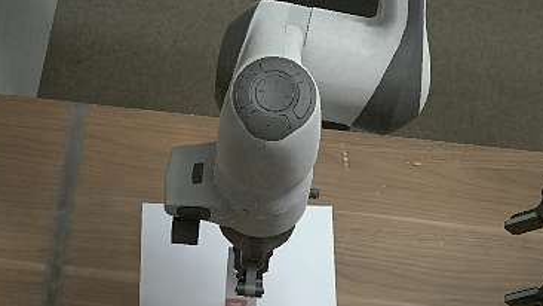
What distance separates the spot at (x=396, y=103) from the camera? -> Looks like 4.0 ft.
Estimate, in the real 3D scene, the distance from the spot at (x=131, y=257) to the spot at (x=396, y=103). -> That's roughly 1.6 ft.
What depth would a depth sensor at the camera report for the spot at (x=57, y=83)? -> Maybe 8.9 ft.
How far back from the lens is the spot at (x=114, y=222)? -> Somewhere near 5.3 ft.
please estimate depth for the spot at (x=524, y=280) -> Roughly 5.3 ft from the viewpoint.
So how far away from us is the spot at (x=476, y=296) in this picture? -> It's roughly 5.2 ft from the lens.
What's the range from the camera to the spot at (x=248, y=222)? -> The camera is 4.1 ft from the spot at (x=248, y=222).
Any idea how far the spot at (x=476, y=296) is from the spot at (x=114, y=222)? -> They're about 1.4 ft apart.
